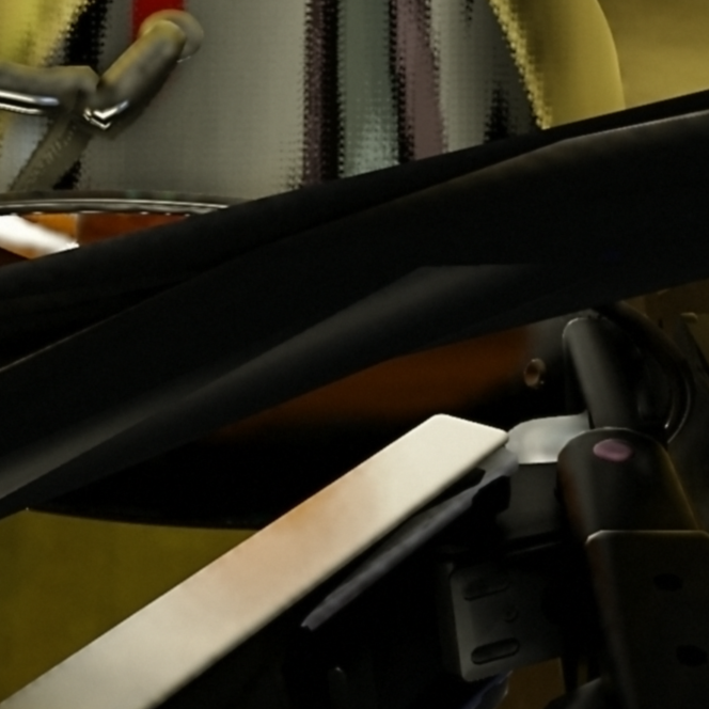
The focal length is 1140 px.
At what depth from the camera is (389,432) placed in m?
0.216

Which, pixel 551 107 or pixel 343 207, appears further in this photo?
pixel 551 107

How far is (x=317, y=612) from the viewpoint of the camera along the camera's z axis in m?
0.100

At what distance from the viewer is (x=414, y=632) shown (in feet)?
0.382

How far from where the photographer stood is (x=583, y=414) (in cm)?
14.2

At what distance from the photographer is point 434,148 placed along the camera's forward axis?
0.113 meters

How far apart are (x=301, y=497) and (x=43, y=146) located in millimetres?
123

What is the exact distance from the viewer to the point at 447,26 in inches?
4.75

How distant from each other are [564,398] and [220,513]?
0.070 meters

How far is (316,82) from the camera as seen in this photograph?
0.111m

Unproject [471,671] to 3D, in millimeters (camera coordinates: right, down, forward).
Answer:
(12, 33, 121)

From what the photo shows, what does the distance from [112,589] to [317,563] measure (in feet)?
1.211

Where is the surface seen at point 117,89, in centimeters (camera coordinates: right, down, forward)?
(-2.2, -2.4, 10.4)

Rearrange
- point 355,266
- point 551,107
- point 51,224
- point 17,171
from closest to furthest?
point 355,266 → point 17,171 → point 551,107 → point 51,224

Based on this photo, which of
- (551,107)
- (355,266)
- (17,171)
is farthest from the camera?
(551,107)

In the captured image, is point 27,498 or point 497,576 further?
point 497,576

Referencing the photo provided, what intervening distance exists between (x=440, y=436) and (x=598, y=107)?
4.7 cm

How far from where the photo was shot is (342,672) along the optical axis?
104 mm

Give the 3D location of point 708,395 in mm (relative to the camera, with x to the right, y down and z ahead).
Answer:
(45, 5, 145)

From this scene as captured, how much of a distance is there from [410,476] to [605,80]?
62 millimetres

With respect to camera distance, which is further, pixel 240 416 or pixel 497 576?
pixel 497 576

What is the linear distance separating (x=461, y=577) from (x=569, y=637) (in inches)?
0.65

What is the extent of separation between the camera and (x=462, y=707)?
0.394 feet
